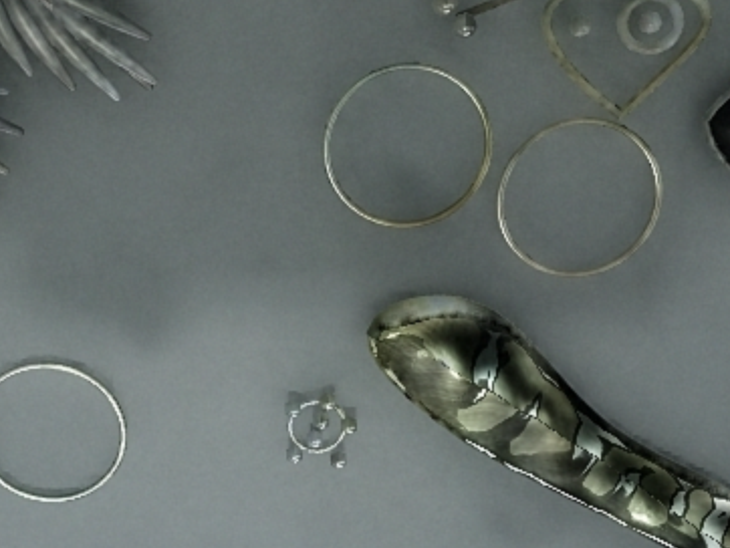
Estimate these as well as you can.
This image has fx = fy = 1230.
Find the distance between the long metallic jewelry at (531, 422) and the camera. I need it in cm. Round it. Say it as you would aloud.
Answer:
Sixteen centimetres.
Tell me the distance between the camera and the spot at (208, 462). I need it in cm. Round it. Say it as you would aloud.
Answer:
Sixteen centimetres.
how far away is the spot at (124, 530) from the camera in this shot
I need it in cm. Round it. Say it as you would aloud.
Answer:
Sixteen centimetres.
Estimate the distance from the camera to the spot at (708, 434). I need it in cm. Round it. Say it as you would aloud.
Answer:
Sixteen centimetres.
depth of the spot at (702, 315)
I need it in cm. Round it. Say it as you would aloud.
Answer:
Sixteen centimetres.
